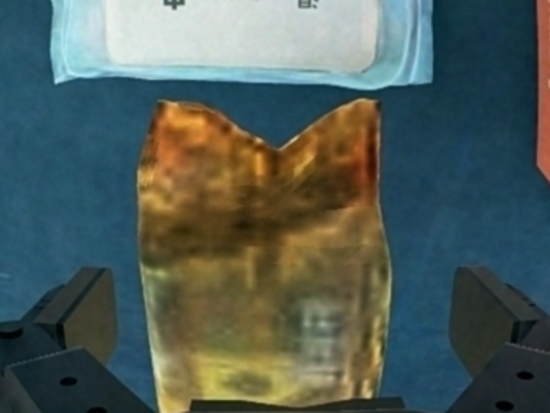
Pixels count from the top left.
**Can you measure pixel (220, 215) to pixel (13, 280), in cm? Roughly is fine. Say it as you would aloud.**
thirty-four centimetres

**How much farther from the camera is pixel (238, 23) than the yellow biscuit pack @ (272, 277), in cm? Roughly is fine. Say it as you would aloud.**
eleven centimetres

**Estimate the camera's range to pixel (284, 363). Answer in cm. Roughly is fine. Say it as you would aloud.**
thirteen centimetres

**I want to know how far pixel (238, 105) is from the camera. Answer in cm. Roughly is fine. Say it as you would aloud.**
thirty-two centimetres

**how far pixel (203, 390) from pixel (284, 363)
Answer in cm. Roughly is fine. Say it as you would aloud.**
two centimetres

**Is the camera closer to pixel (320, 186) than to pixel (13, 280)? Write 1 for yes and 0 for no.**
1

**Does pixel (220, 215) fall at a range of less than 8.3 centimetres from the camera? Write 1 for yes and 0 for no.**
0

